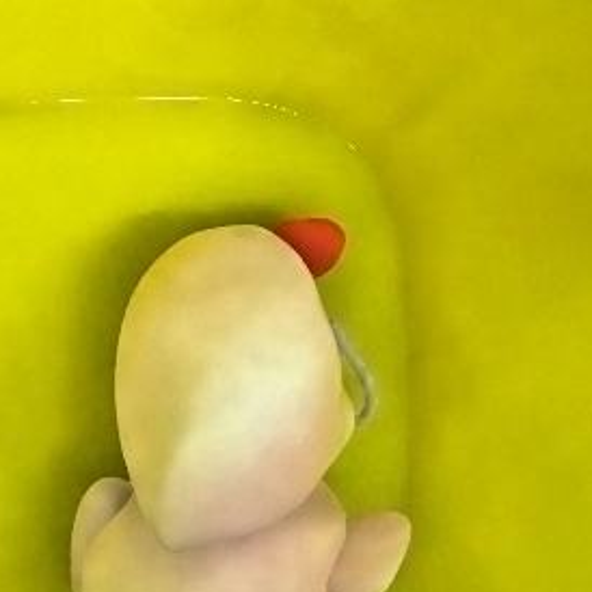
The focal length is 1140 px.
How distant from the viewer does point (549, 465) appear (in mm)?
169

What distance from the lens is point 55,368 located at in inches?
6.73

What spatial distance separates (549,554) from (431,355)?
0.110ft

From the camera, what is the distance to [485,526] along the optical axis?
7.08 inches

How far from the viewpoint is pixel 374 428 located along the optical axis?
0.183 metres

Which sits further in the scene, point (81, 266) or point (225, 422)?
point (81, 266)

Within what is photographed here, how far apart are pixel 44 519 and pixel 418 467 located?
0.059m

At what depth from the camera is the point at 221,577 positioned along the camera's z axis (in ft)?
0.486

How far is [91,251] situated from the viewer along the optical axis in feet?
0.545

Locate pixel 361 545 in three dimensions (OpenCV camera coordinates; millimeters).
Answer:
(9, 34, 160)

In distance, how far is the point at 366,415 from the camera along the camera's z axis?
0.169 meters

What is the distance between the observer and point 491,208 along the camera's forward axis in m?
0.162

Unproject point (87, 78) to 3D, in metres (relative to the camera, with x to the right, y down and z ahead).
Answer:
(-0.029, -0.030, 0.155)

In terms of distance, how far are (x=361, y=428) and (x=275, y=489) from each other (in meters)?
0.037

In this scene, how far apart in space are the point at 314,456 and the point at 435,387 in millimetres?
35
